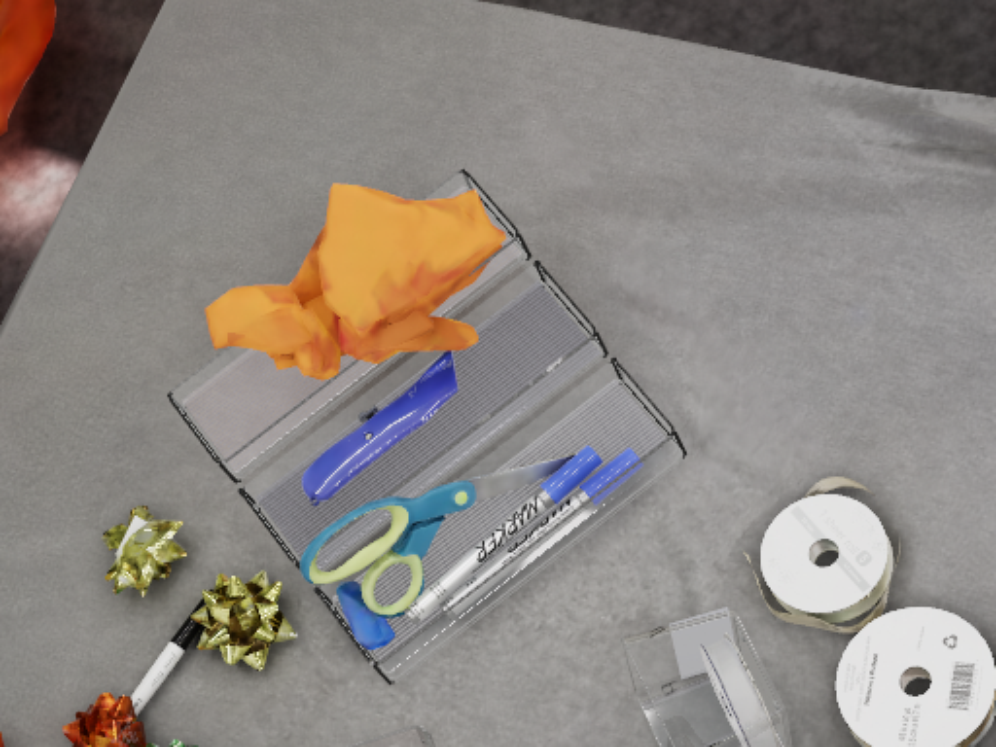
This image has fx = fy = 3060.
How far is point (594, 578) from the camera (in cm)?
202.4
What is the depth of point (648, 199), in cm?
213.8
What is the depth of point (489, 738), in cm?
199.4
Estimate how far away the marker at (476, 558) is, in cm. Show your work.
Actual span ≈ 12.3 cm
Edge pixels: (410, 618), (549, 494)
Apparent span = sqrt((549 - 410)^2 + (618 - 494)^2) = 186 px
Distance = focal length * actual span / apparent span = 3060 * 12.3 / 186 = 202.4 cm
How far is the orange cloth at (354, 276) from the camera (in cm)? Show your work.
Actual span ≈ 11.4 cm
Edge pixels: (351, 355), (358, 187)
Apparent span = sqrt((358 - 351)^2 + (355 - 187)^2) = 168 px
Distance = focal length * actual span / apparent span = 3060 * 11.4 / 168 = 207.6 cm
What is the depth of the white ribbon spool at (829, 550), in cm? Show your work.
Actual span ≈ 10.4 cm
Edge pixels: (814, 625), (844, 476)
Apparent span = sqrt((844 - 814)^2 + (625 - 476)^2) = 152 px
Distance = focal length * actual span / apparent span = 3060 * 10.4 / 152 = 209.4 cm
